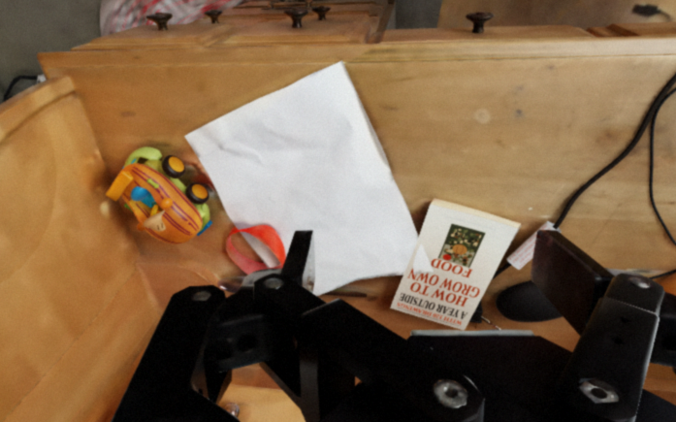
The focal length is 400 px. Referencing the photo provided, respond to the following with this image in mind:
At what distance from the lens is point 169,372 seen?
0.081 metres

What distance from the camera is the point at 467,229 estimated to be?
0.478m

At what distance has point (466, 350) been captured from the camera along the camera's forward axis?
3.54 inches

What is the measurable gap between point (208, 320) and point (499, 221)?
1.408 ft

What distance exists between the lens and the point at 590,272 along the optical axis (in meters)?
0.121

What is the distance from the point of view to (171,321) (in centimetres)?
9.7

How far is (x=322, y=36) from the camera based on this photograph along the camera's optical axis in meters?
0.450

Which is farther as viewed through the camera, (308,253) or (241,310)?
(308,253)

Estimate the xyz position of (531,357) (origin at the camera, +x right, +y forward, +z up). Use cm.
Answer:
(4.2, 8.8, -3.2)

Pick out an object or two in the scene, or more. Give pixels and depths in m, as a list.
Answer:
- red band (269, 239): 0.526 m
- white paperback book (468, 264): 0.501 m
- orange toy car (187, 218): 0.490 m

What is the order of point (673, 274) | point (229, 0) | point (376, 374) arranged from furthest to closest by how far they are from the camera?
point (229, 0) > point (673, 274) > point (376, 374)

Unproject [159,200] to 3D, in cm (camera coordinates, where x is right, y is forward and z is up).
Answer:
(-21.0, 47.8, 1.3)

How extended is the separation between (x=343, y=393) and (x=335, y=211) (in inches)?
16.02

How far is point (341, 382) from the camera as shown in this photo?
0.325 feet

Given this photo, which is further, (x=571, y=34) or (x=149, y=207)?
(x=149, y=207)

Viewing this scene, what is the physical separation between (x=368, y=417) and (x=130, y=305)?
609 millimetres

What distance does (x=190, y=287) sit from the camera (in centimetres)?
11.1

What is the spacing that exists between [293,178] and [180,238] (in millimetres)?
159
